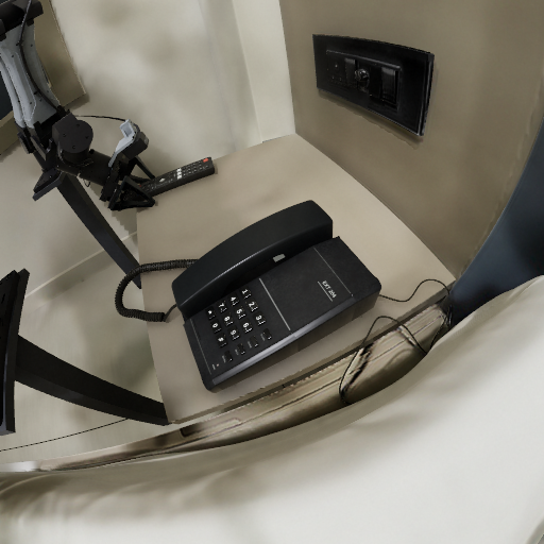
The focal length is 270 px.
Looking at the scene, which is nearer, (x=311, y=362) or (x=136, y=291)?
(x=311, y=362)

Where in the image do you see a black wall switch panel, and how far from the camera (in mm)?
[335,78], 311 mm

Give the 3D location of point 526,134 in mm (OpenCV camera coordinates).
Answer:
(207, -112, 124)

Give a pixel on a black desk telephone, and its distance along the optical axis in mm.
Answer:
(311,303), 244 mm

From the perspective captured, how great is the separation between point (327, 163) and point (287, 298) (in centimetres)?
31.8

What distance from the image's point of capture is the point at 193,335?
0.852 feet

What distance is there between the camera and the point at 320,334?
250 mm

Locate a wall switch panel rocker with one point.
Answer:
[376, 83]

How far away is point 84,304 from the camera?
32.41 inches

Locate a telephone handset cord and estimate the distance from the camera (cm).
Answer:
(154, 318), 29.9 cm

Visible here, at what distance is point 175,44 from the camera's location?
49.0 cm

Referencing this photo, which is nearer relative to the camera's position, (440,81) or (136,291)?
(440,81)

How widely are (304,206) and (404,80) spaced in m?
0.189

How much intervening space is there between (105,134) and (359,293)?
77.8 cm

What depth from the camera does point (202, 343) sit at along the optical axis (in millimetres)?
251

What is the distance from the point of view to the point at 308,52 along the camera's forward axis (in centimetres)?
33.8

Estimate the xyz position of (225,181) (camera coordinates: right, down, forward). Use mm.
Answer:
(-85, -166, 463)

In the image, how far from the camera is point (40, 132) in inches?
10.97

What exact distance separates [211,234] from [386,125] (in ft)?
0.948

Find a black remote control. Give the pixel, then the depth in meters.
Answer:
(202,165), 0.477 meters

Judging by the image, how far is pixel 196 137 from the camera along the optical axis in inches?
28.82
